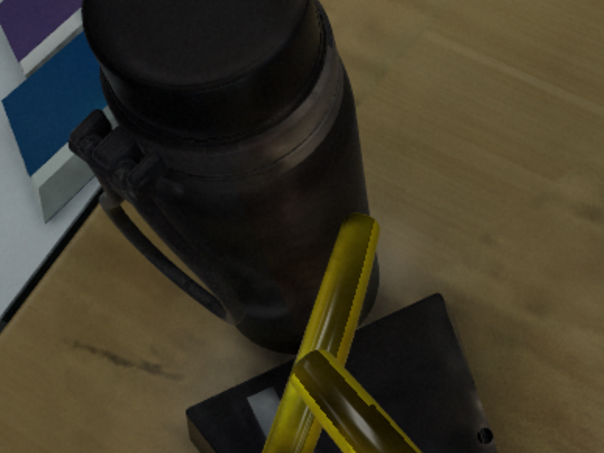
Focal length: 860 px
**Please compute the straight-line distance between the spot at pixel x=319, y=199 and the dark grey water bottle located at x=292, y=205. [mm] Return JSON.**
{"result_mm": 13}

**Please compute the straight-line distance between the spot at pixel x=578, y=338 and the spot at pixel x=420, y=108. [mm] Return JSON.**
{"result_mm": 160}

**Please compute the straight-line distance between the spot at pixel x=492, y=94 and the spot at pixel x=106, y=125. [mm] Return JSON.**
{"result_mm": 277}

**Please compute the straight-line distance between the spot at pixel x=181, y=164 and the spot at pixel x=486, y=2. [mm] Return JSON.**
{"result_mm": 315}

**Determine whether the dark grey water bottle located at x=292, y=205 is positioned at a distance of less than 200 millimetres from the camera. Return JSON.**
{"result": false}

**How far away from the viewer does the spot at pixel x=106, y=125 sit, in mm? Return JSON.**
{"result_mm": 283}

